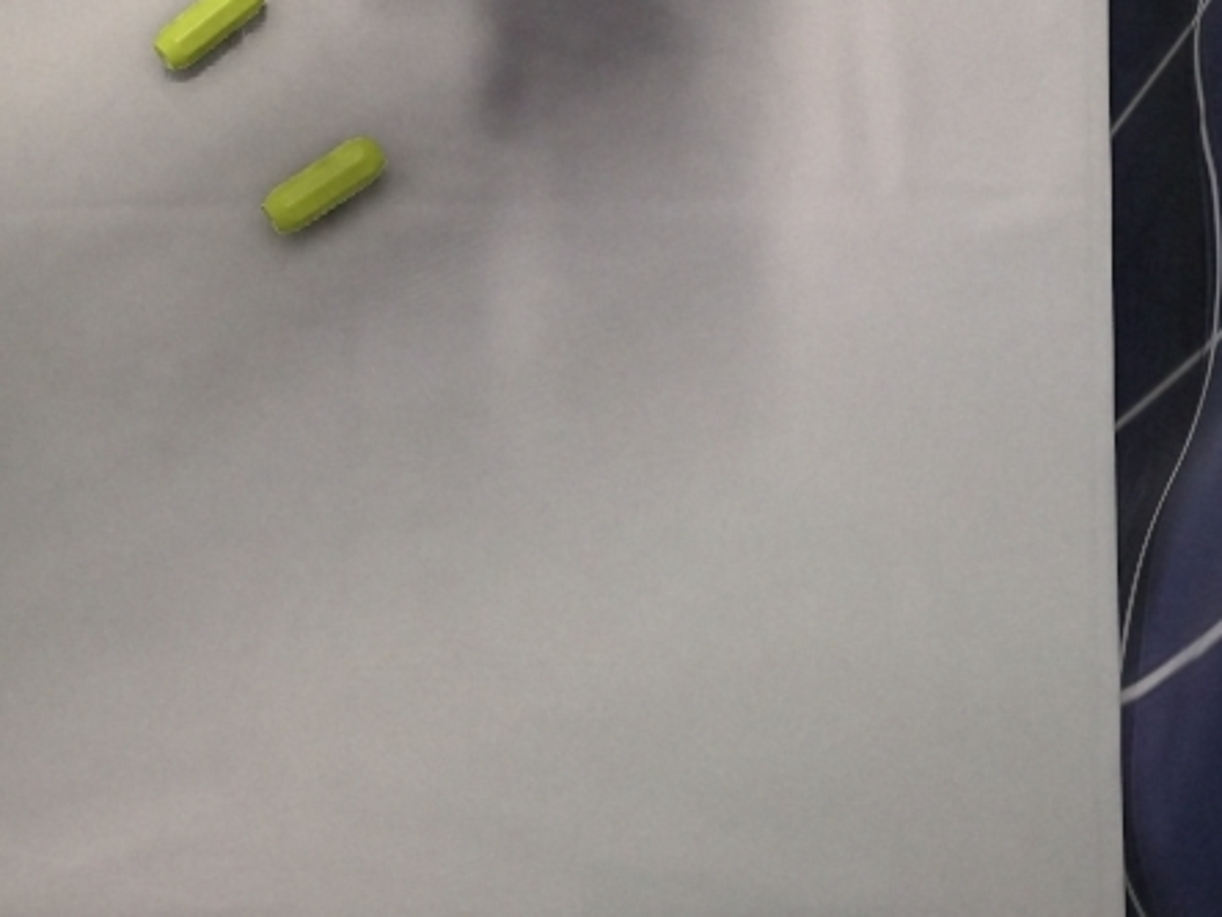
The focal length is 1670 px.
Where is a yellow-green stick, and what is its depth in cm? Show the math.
Position in the image: (348, 174)
Endpoints: (270, 220), (379, 148)
Size in pixels = √((379 − 270)² + (220 − 148)²) = 131 px
Real size ≈ 5.3 cm
Depth = focal length × real size ÷ size in pixels = 1670 × 5.3 ÷ 131 = 67.6 cm
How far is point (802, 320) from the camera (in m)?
0.647
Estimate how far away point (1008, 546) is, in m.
0.608
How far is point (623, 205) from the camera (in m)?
0.671
